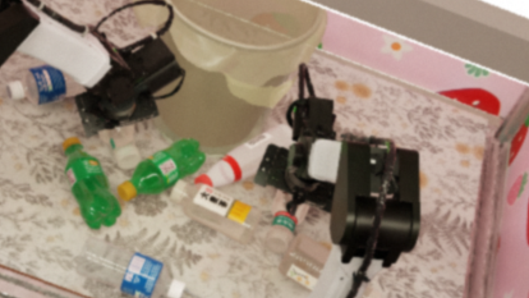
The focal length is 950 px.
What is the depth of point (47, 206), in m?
1.502
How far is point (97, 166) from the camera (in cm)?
149.8
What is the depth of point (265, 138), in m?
1.623
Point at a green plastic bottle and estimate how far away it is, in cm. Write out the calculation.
Position in the image: (96, 193)
Edges: (69, 145), (109, 227)
Size in the image = √((109 − 69)² + (227 − 145)²) = 91 px
Physical size ≈ 15.3 cm
Depth = focal length × physical size ÷ size in the image = 950 × 15.3 ÷ 91 = 159.7 cm
